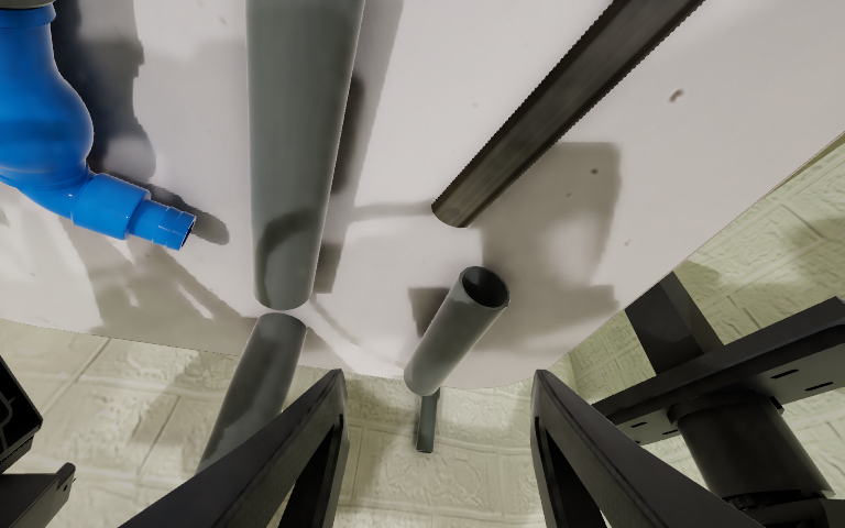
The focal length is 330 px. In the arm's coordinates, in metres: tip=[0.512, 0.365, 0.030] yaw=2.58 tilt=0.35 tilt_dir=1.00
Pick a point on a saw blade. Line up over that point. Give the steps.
Saw blade: pixel (567, 85)
Spot straight below the gripper: (434, 227)
Gap right in the picture ≈ 0.041 m
Gap up in the picture ≈ 0.057 m
Picture right, in the arm's axes = (cos(yaw), sin(yaw)) = (cos(2.58), sin(2.58)) = (-0.846, 0.533)
Picture up, in the arm's axes = (-sin(yaw), cos(yaw)) = (-0.533, -0.846)
Move = gap right * picture right + gap up * picture up = 0.041 * (-0.846, 0.533) + 0.057 * (-0.533, -0.846) = (-0.065, -0.026) m
New position = tip + move = (0.512, 0.365) + (-0.065, -0.026) = (0.447, 0.339) m
Length of the move = sqrt((-0.065)^2 + (-0.026)^2) = 0.070 m
Lined up before the move (within 0.02 m)? 0.070 >= 0.02, so no
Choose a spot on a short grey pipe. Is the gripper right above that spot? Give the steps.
Short grey pipe: pixel (484, 298)
Spot straight below the gripper: (434, 227)
Gap right in the picture ≈ 0.025 m
Gap up in the picture ≈ -0.043 m
Picture right, in the arm's axes = (cos(yaw), sin(yaw)) = (cos(2.58), sin(2.58)) = (-0.846, 0.533)
Picture up, in the arm's axes = (-sin(yaw), cos(yaw)) = (-0.533, -0.846)
Move = gap right * picture right + gap up * picture up = 0.025 * (-0.846, 0.533) + (-0.043) * (-0.533, -0.846) = (0.002, 0.050) m
New position = tip + move = (0.512, 0.365) + (0.002, 0.050) = (0.514, 0.415) m
Length of the move = sqrt(0.002^2 + 0.050^2) = 0.050 m
Lined up (within 0.02 m)? 0.050 >= 0.02, so no
